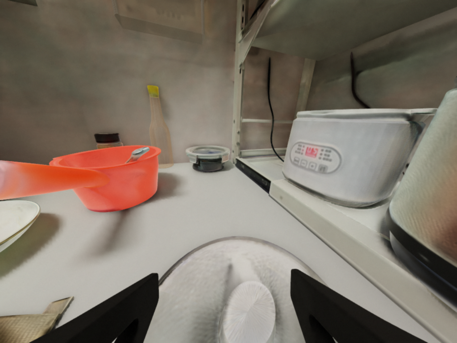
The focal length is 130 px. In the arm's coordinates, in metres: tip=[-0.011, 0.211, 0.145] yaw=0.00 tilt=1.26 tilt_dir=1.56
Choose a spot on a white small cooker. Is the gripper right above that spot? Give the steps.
White small cooker: at (344, 159)
Going straight down, the gripper lands at: (222, 331)
Error right in the picture ≈ 0.174 m
Error up in the picture ≈ 0.153 m
Picture right, in the arm's axes = (cos(yaw), sin(yaw)) = (cos(0.00), sin(0.00)) = (1.000, 0.000)
Picture up, in the arm's axes = (-sin(yaw), cos(yaw)) = (0.000, 1.000)
Move = error right × picture right + error up × picture up = 0.174 × (1.000, 0.000) + 0.153 × (0.000, 1.000) = (0.174, 0.153) m
Target = tip + move = (-0.011, 0.211) + (0.174, 0.153) = (0.163, 0.364) m
Distance to move = √(0.174² + 0.153²) = 0.232 m
Lined up (within 0.02 m)? 0.232 ≥ 0.02, so no
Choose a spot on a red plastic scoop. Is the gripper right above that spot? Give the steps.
Red plastic scoop: at (95, 169)
Going straight down, the gripper lands at: (222, 331)
Error right in the picture ≈ -0.204 m
Error up in the picture ≈ 0.155 m
Picture right, in the arm's axes = (cos(yaw), sin(yaw)) = (cos(0.00), sin(0.00)) = (1.000, 0.000)
Picture up, in the arm's axes = (-sin(yaw), cos(yaw)) = (0.000, 1.000)
Move = error right × picture right + error up × picture up = -0.204 × (1.000, 0.000) + 0.155 × (0.000, 1.000) = (-0.204, 0.155) m
Target = tip + move = (-0.011, 0.211) + (-0.204, 0.155) = (-0.215, 0.366) m
Distance to move = √((-0.204)² + 0.155²) = 0.256 m
Lined up (within 0.02 m)? 0.256 ≥ 0.02, so no
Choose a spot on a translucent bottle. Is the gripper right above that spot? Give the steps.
Translucent bottle: at (163, 133)
Going straight down, the gripper lands at: (222, 331)
Error right in the picture ≈ -0.204 m
Error up in the picture ≈ 0.398 m
Picture right, in the arm's axes = (cos(yaw), sin(yaw)) = (cos(0.00), sin(0.00)) = (1.000, 0.000)
Picture up, in the arm's axes = (-sin(yaw), cos(yaw)) = (0.000, 1.000)
Move = error right × picture right + error up × picture up = -0.204 × (1.000, 0.000) + 0.398 × (0.000, 1.000) = (-0.204, 0.398) m
Target = tip + move = (-0.011, 0.211) + (-0.204, 0.398) = (-0.215, 0.609) m
Distance to move = √((-0.204)² + 0.398²) = 0.447 m
Lined up (within 0.02 m)? 0.447 ≥ 0.02, so no
